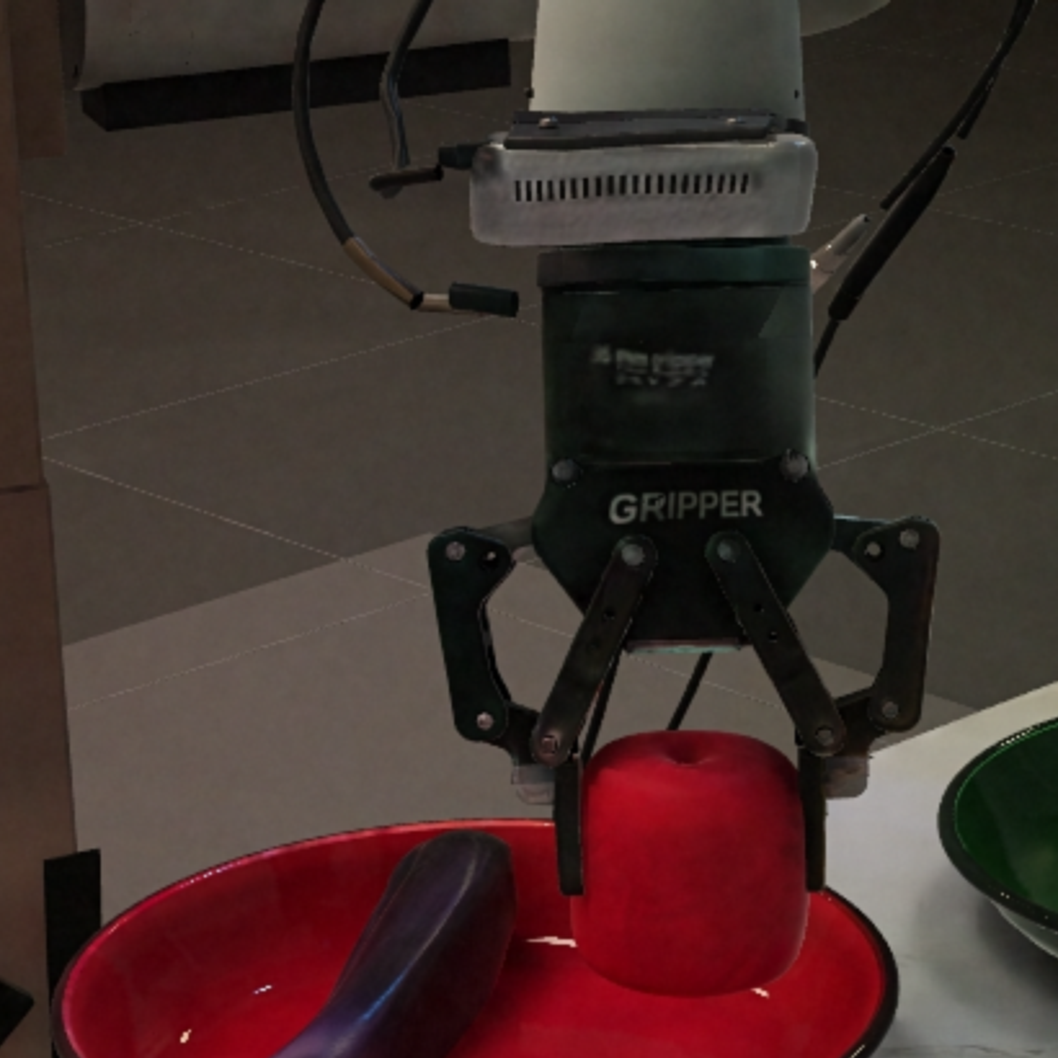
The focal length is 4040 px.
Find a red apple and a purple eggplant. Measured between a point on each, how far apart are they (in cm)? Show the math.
Red apple: pixel (667, 858), depth ≈ 109.5 cm
Purple eggplant: pixel (370, 1012), depth ≈ 114.8 cm
Gap in the image plane ≈ 9.3 cm
Depth gap = 114.8 − 109.5 = 5.3 cm
Total distance = √(gap in the image plane² + depth gap²) = √(9.3² + 5.3²) = 10.7 cm
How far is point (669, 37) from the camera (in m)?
1.07
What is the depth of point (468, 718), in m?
1.12
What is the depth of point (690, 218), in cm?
101.4
